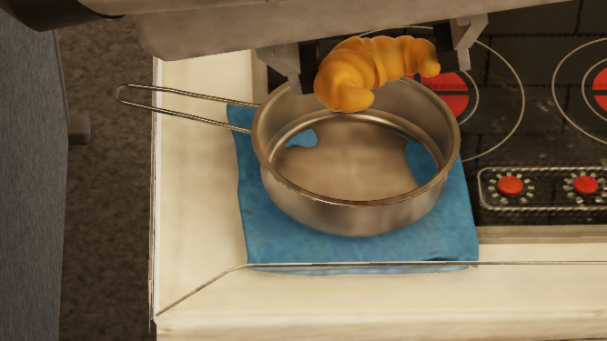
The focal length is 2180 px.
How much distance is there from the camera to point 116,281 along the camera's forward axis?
1951mm

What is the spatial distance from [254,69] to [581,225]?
0.629 ft

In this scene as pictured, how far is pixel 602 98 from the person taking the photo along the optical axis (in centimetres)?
110.3

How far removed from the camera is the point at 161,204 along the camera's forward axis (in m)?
1.043

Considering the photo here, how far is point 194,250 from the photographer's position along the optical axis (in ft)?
3.348

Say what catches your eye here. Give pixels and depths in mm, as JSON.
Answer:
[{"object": "silver metal pot", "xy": [334, 179], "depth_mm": 1044}, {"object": "golden orange croissant", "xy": [364, 68], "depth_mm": 987}]

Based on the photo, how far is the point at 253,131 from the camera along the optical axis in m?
1.027

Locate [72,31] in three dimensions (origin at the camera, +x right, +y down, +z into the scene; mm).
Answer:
(-234, -141, 2208)

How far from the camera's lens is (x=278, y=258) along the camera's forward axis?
1.009 meters

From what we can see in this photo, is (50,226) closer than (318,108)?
No

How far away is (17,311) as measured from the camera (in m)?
1.629

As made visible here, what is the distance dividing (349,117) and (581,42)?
14.2 centimetres

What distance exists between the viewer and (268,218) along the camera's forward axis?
3.365 ft

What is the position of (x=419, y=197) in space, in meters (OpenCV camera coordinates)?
(0.054, 0.013, 1.008)

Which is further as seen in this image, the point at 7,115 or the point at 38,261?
the point at 38,261

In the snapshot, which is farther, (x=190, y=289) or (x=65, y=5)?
(x=190, y=289)

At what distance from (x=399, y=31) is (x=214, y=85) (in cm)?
10.4

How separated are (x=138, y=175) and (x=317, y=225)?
105.5cm
